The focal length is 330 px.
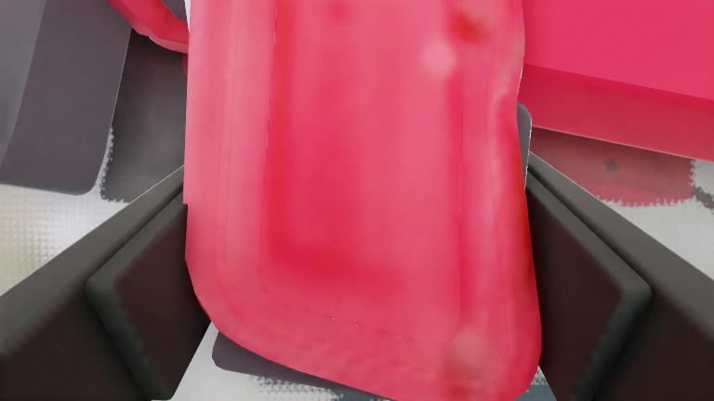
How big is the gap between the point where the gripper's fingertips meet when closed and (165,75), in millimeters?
79

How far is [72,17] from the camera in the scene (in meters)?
0.071

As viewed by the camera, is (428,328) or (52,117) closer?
(428,328)

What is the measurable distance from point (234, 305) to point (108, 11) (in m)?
0.082

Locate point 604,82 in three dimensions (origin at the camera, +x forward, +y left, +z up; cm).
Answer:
(6.0, -4.5, 2.2)

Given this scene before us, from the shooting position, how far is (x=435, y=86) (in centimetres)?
5.2

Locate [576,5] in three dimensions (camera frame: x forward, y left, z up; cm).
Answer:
(6.1, -4.1, 3.7)

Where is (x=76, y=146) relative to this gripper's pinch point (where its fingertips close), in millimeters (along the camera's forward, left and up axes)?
(0, 67, 12)

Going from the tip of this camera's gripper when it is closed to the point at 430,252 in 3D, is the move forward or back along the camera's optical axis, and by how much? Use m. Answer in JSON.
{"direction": "back", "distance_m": 0.027}

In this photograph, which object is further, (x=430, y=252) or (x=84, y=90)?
(x=84, y=90)

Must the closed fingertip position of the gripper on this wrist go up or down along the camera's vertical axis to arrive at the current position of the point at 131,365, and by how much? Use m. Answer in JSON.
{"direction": "down", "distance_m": 0.022}

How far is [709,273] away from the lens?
0.310ft

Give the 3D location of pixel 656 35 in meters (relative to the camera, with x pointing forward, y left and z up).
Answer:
(0.060, -0.055, 0.030)

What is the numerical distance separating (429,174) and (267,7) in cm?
3.9

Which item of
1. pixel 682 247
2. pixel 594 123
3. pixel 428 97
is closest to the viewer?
pixel 428 97

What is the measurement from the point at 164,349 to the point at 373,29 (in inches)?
2.24

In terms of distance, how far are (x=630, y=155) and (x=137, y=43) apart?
0.158 meters

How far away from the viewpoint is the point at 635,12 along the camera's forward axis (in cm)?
6.1

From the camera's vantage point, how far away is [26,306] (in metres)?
0.032

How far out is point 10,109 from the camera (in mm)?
63

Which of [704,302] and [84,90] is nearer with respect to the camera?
[704,302]

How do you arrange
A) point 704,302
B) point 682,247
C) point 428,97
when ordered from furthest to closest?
point 682,247, point 428,97, point 704,302

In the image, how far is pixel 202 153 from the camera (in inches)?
2.03

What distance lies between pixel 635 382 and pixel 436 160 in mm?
35

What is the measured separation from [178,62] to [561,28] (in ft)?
0.345

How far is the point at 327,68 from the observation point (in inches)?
2.06

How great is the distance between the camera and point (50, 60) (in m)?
0.068
